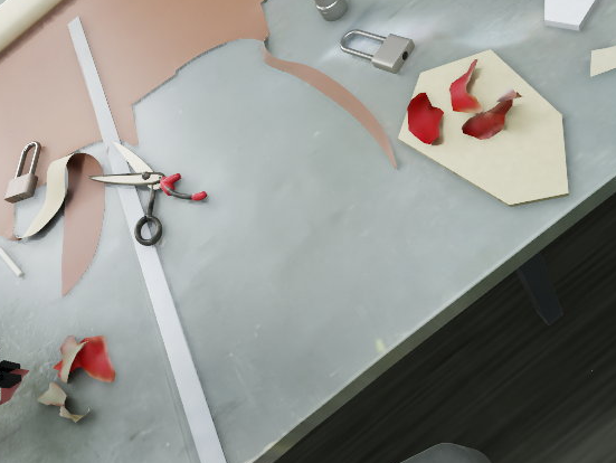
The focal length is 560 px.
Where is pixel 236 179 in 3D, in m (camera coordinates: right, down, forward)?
(-0.089, -0.069, 0.730)

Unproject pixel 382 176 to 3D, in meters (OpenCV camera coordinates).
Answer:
(0.087, -0.064, 0.623)

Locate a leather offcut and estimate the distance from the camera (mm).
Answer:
[100,362], 710 mm

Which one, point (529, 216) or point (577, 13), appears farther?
point (577, 13)

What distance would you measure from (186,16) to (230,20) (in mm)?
105

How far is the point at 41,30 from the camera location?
44.85 inches

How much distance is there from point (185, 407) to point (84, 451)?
137 millimetres

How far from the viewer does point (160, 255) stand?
2.428ft

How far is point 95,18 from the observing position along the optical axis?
106.5 centimetres

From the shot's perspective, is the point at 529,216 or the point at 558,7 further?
the point at 558,7

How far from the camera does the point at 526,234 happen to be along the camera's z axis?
51.7 cm

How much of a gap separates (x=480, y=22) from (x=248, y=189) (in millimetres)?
353

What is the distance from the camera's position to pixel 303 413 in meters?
0.561

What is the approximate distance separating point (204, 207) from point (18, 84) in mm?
585

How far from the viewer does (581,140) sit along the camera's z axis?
20.63 inches

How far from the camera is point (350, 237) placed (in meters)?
0.613

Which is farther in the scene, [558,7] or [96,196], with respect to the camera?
[96,196]

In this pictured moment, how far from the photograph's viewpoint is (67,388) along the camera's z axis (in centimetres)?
72.4
